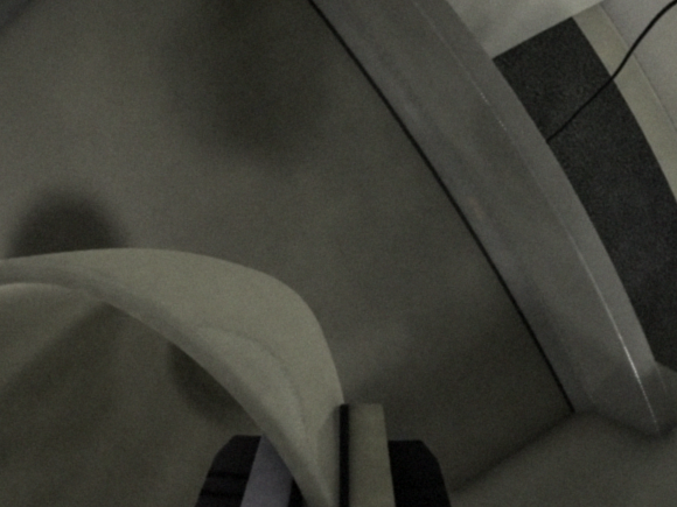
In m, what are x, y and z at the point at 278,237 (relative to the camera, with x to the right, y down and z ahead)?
(-0.032, -0.009, 0.241)

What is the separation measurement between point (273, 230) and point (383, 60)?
0.347ft

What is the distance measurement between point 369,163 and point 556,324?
130 mm

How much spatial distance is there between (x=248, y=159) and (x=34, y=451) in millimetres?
188

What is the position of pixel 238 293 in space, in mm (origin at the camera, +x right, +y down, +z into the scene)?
(-13, 5, 61)

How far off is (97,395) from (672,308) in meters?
1.22

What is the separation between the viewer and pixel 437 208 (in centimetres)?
23.8

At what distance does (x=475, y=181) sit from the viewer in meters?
0.22

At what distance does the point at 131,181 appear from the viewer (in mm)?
241

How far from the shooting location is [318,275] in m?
0.24

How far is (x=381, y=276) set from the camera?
0.24 m

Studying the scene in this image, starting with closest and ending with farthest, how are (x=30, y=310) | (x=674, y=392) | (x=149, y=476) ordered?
(x=30, y=310) < (x=149, y=476) < (x=674, y=392)

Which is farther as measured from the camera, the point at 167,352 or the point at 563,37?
the point at 563,37

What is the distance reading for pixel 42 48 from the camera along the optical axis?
23.7 cm

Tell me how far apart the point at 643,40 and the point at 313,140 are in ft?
2.89

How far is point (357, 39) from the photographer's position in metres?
0.23

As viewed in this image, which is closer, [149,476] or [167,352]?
[149,476]

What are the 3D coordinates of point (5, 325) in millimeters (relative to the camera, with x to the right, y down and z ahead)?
(-56, 11, 62)

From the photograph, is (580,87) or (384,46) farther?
(580,87)

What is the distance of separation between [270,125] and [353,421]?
0.20 meters

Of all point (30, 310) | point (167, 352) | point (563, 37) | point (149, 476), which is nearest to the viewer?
point (30, 310)

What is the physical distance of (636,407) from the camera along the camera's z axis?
7.19 inches

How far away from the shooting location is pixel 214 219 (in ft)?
0.79
